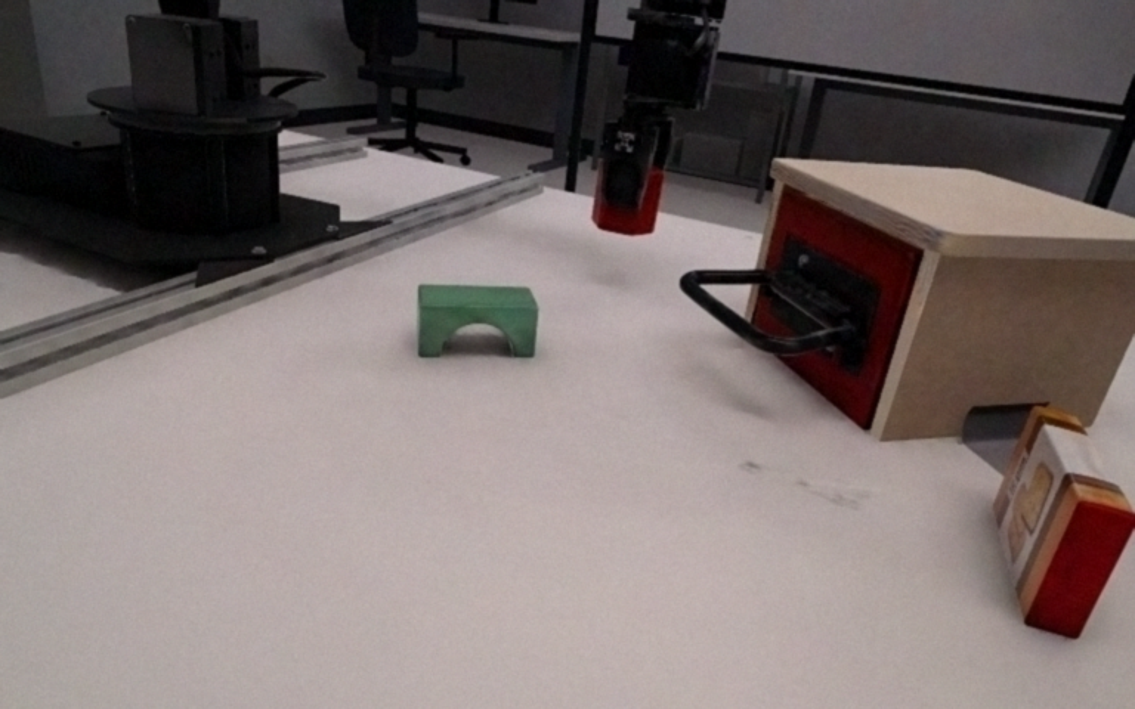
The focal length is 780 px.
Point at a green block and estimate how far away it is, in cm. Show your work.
Pixel: (452, 309)
Opposite edges: (416, 320), (537, 320)
Span in the image = 537 - 416 = 121 px
Real span ≈ 6.1 cm
Distance = focal length × real span / span in the image = 780 × 6.1 / 121 = 39.3 cm
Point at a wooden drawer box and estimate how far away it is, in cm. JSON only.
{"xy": [983, 306], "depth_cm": 34.8}
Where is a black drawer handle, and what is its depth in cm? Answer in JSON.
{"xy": [835, 336], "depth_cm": 36.4}
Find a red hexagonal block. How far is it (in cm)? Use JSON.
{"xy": [608, 222], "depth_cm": 49.8}
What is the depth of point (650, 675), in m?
0.224
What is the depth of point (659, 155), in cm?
51.1
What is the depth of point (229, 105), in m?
0.465
